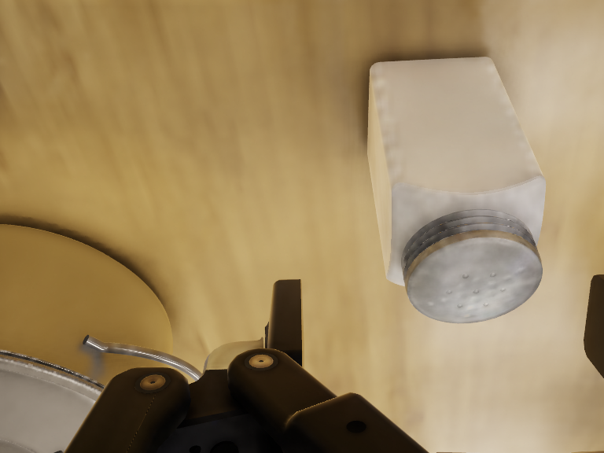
I want to know how far the white salt shaker near 425,164 is from the camera.
(A) 16cm (B) 24cm
A
Is the spot at pixel 487,223 or is the spot at pixel 593,449 the farther one from the camera?
(A) the spot at pixel 487,223 (B) the spot at pixel 593,449
B
What depth would a depth sensor at the camera report for the spot at pixel 344,127?
(A) 41cm (B) 20cm (C) 10cm (D) 81cm
B
Is the spot at pixel 417,433 set back farther from the camera than the spot at pixel 321,232?
(A) No (B) Yes
B
Tell me the distance between the spot at pixel 593,449 and the white salt shaker near 425,164.
(A) 43cm (B) 26cm (C) 70cm
B
